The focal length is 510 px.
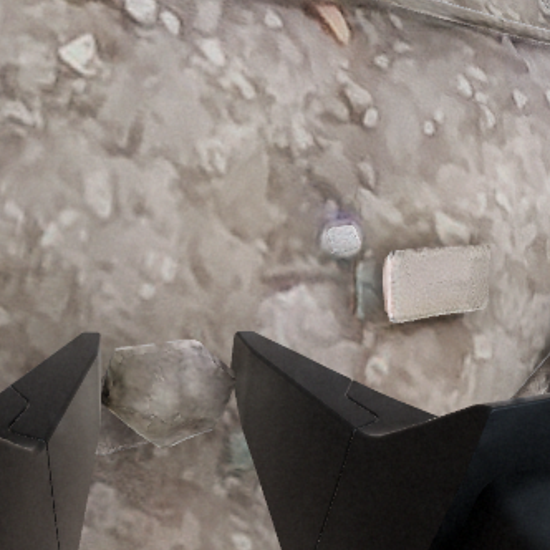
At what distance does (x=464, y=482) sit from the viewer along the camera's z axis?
1.81 inches

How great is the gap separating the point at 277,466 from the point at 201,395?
0.083ft

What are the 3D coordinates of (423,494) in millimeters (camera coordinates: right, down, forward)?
(17, 23, 51)

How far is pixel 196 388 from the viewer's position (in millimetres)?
102

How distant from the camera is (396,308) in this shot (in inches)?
6.72

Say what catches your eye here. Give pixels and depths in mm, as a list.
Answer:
- flat beige rectangular block (463,285): 185 mm

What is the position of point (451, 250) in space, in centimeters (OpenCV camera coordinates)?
(6.7, -0.9, 18.5)

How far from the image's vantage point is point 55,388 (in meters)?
0.07

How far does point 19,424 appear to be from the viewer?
55 millimetres

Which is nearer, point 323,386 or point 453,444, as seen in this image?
point 453,444

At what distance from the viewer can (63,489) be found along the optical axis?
6.2cm

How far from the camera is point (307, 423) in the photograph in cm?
7.6

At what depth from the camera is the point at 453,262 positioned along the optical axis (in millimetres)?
185

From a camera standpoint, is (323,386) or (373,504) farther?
(323,386)

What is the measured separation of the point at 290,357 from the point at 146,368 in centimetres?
2.9

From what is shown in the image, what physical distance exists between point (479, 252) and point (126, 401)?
14.7 centimetres
